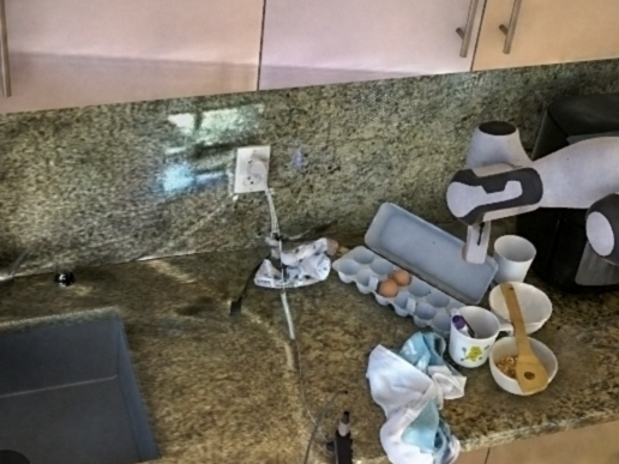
Query: Depth-wise, which is further back, the egg carton @ (x=392, y=228) or the spot at pixel (x=368, y=76)?
1. the spot at pixel (x=368, y=76)
2. the egg carton @ (x=392, y=228)
Result: 2
Query: camera to the spot at pixel (x=378, y=74) longer than camera to the spot at pixel (x=334, y=259)?
1. No
2. Yes
Result: 1
Query: The spot at pixel (x=468, y=44) nearer to the lens than the white mug @ (x=462, y=353)?
1. No
2. Yes
Result: 2
Query: I want to know how far the spot at pixel (x=242, y=133) is from the camera.
1. 230 centimeters
2. 115 centimeters
3. 58 centimeters
4. 29 centimeters
Result: 1
Query: For the log: distance between the spot at pixel (x=516, y=47) and the egg carton @ (x=392, y=228)?
1. 104 centimeters
2. 62 centimeters
3. 176 centimeters
4. 36 centimeters
Result: 2
Query: In three-dimensional space, how far apart are the white mug @ (x=462, y=353) and the spot at pixel (x=468, y=44)?
1. 32 centimeters
2. 128 centimeters
3. 254 centimeters
4. 64 centimeters
Result: 4
Query: How far would I have to move to get from the spot at pixel (x=427, y=451) to the spot at pixel (x=368, y=76) in a straight line?
1. 68 centimeters
2. 255 centimeters
3. 105 centimeters
4. 164 centimeters
Result: 1
Query: the depth at the spot at pixel (x=516, y=47)?
1. 110 centimeters
2. 61 centimeters
3. 199 centimeters
4. 34 centimeters
Result: 3
